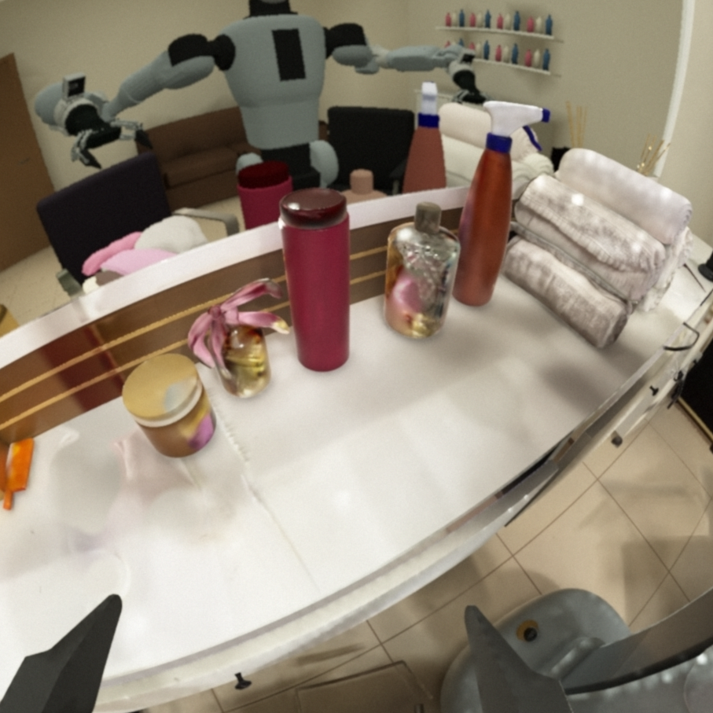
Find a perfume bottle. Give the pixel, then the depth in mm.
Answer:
[228,352], 344 mm

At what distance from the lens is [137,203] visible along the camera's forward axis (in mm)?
281

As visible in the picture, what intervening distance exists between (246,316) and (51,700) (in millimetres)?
339

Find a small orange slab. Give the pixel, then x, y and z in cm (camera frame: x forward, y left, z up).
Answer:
(12, 483), at (28.4, 38.4, -13.6)

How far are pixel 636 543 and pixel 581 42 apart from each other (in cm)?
156.2

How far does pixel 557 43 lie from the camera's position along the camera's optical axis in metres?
0.377

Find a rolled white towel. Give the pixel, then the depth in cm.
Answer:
(611, 189), 42.0 cm

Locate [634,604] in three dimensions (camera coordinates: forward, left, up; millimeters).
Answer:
(912, -1041, -852)

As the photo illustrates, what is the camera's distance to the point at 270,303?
17.28 inches

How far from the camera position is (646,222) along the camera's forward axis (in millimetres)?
394

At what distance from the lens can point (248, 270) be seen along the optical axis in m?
0.394

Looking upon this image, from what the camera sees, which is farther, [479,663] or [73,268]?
[73,268]

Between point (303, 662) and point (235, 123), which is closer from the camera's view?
point (235, 123)

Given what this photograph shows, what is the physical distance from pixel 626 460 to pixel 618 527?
0.336 meters

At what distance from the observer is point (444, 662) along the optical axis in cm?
85.3

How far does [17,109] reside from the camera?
166 mm

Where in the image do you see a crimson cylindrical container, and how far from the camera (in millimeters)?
[305, 267], 326 millimeters

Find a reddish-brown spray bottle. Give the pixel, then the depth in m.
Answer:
(473, 287), 0.488 m

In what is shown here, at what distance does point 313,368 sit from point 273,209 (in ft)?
0.578

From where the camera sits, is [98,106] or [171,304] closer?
[98,106]

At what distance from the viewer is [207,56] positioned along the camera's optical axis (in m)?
0.232

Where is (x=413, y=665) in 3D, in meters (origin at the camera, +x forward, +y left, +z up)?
(0.850, -0.191, -0.893)
